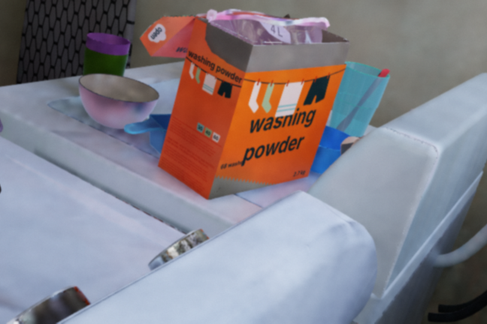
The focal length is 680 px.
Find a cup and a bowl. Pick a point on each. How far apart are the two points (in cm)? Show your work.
Cup: at (110, 48), depth ≈ 109.0 cm
Bowl: at (129, 98), depth ≈ 109.0 cm
Gap in the image plane ≈ 8.7 cm
Depth gap = 109.0 − 109.0 = 0.0 cm
Distance = √(gap in the image plane² + depth gap²) = √(8.7² + 0.0²) = 8.7 cm
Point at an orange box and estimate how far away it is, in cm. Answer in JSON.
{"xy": [244, 109], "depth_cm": 84.6}
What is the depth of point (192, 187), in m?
0.901
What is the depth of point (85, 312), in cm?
33.8
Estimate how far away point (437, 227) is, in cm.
100.0
